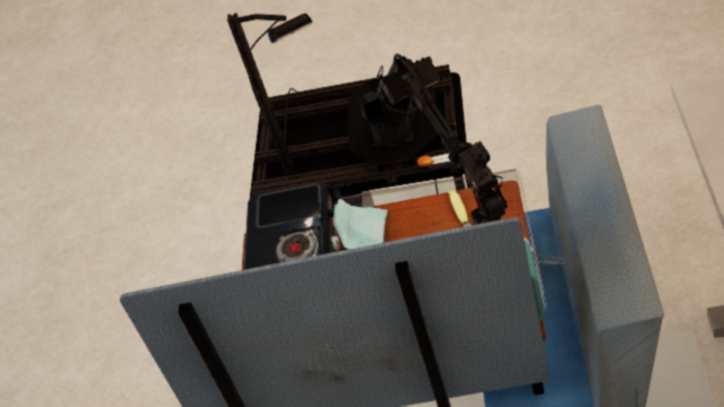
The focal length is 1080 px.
### How far does the surface at 578,187 sit from the spoon near 456,199? Reply in plain English.
Measured point to point, the spoon near 456,199 and the surface at 578,187 are 0.9 feet apart.

### In the actual world, the surface at 628,397 is how far from the light teal cloth near 356,223? Reply in plain English.
The distance from the surface at 628,397 to the light teal cloth near 356,223 is 2.1 feet.

### How far into the scene is the light teal cloth near 356,223, counting from the camera? Reply in plain English.
The light teal cloth near 356,223 is at a depth of 7.3 feet.

### Work out how far the spoon near 456,199 is from the camera's viewpoint. Reply in plain English.
Along the camera's viewing axis, the spoon near 456,199 is 7.2 feet out.

### What's the depth of the surface at 621,389 in this frame? Reply in plain English.
The scene depth at the surface at 621,389 is 6.3 feet.

### Figure out the depth difference between the surface at 574,276 and the closer surface at 318,269
Reply in plain English.
The range offset of the surface at 574,276 beyond the surface at 318,269 is 0.9 feet.

